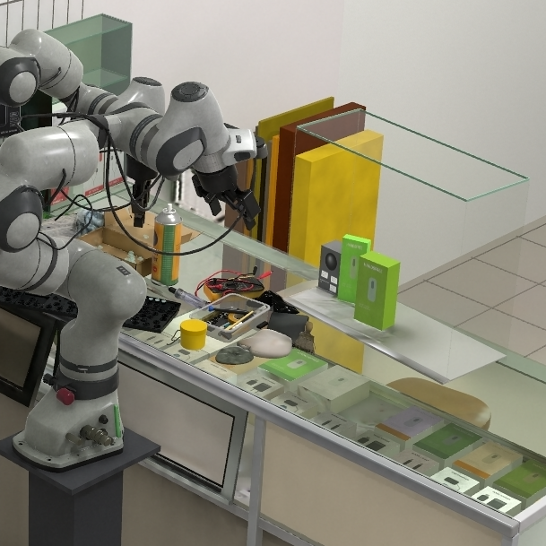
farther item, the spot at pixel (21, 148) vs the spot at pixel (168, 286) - The spot at pixel (168, 286)
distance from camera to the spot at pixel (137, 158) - 3.54 m
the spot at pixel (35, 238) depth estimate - 3.27 m
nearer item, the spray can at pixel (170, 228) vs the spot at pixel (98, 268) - The spot at pixel (98, 268)
